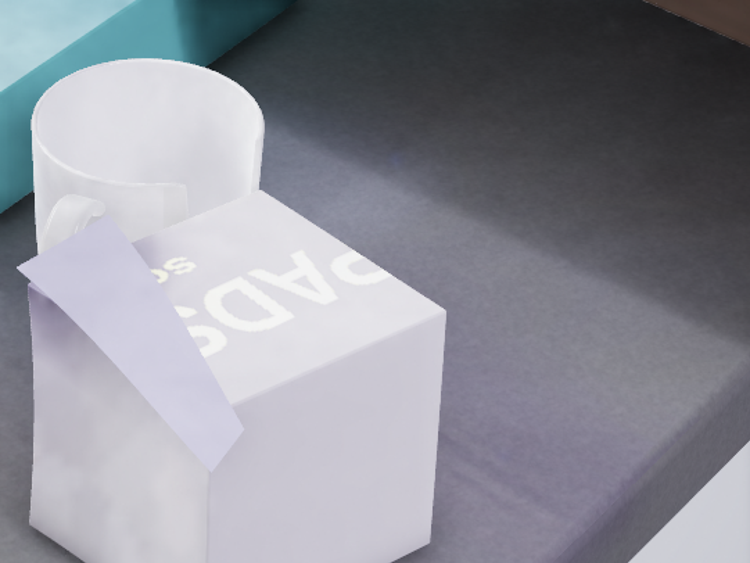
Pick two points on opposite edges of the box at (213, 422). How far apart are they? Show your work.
True span ≈ 12.1 cm
Endpoints: (34, 431), (439, 412)
Span in the image = √((439 − 34)² + (431 − 412)²) = 405 px
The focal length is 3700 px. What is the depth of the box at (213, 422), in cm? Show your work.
Distance = focal length × true span ÷ span in the image = 3700 × 12.1 ÷ 405 = 110.5 cm
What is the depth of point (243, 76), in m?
1.343
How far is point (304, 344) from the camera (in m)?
1.068
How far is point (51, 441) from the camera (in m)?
1.108
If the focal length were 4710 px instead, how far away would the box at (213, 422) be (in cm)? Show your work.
Distance = focal length × true span ÷ span in the image = 4710 × 12.1 ÷ 405 = 140.7 cm
